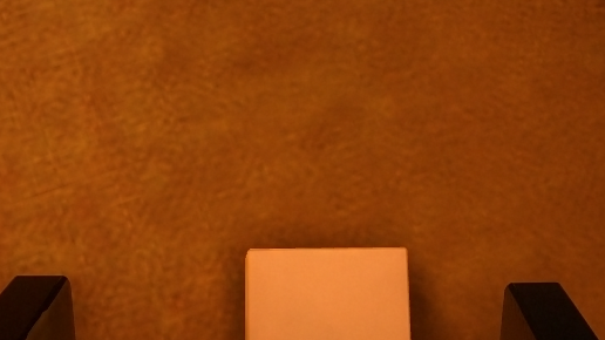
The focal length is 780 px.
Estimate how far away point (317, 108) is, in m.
0.155
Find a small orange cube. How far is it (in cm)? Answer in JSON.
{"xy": [320, 339], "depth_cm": 12.0}
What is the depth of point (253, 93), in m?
0.154
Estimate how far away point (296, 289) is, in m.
0.121
